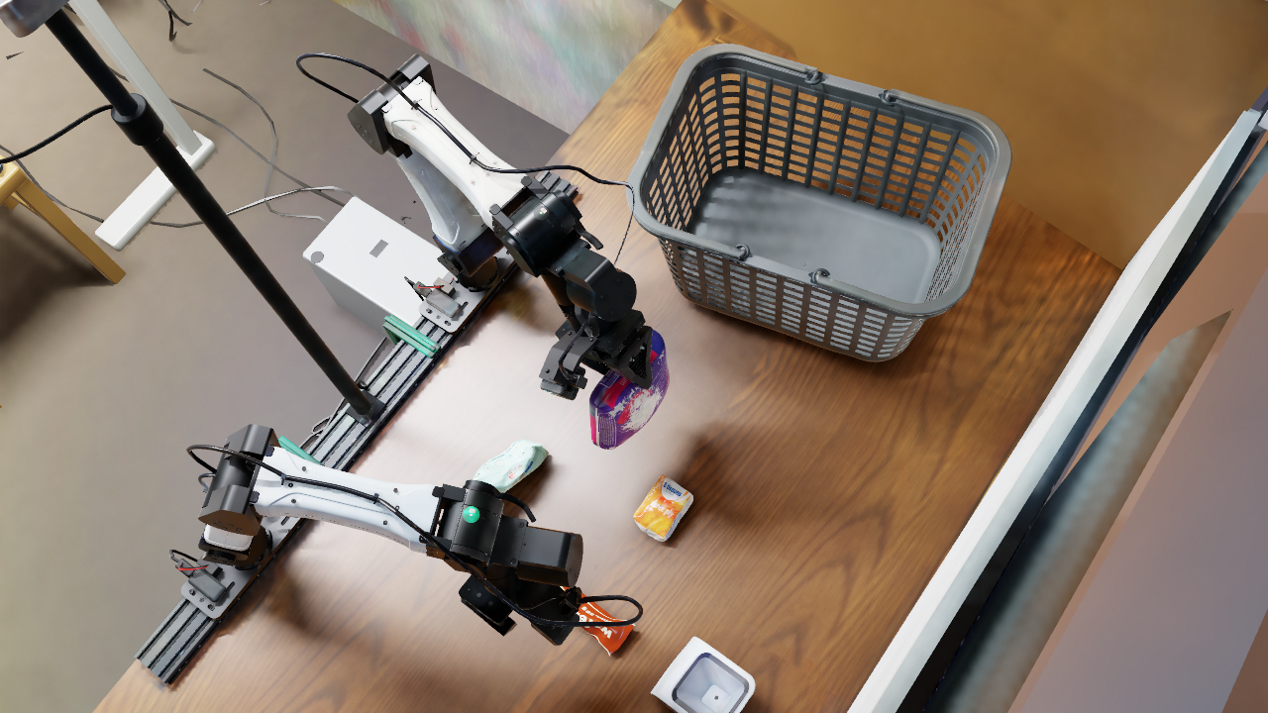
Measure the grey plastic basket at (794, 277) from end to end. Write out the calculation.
True size ≈ 44.0 cm
Edges: (643, 144), (980, 256)
Size in the image = √((980 - 643)² + (256 - 144)²) = 355 px
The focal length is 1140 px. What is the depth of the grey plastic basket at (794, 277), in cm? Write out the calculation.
Depth = focal length × true size / size in the image = 1140 × 44.0 / 355 = 141.3 cm
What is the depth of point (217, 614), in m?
1.51
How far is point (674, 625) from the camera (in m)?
1.49
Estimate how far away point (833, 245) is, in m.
1.67
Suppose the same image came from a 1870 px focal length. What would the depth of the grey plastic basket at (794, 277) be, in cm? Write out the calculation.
Depth = focal length × true size / size in the image = 1870 × 44.0 / 355 = 231.8 cm
